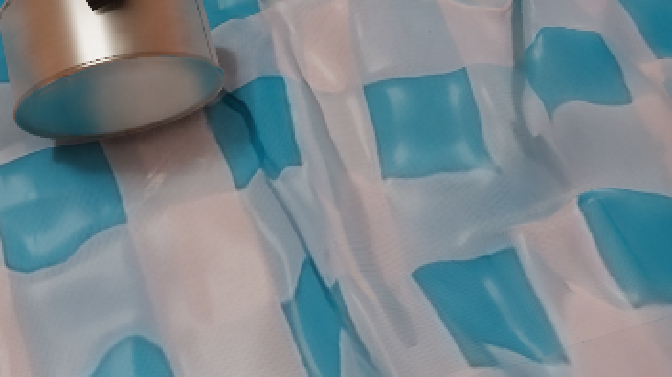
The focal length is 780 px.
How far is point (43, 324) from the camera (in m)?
0.367
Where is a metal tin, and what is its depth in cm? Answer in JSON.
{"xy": [142, 52], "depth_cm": 34.4}
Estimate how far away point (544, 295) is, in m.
0.374
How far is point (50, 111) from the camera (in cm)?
37.1
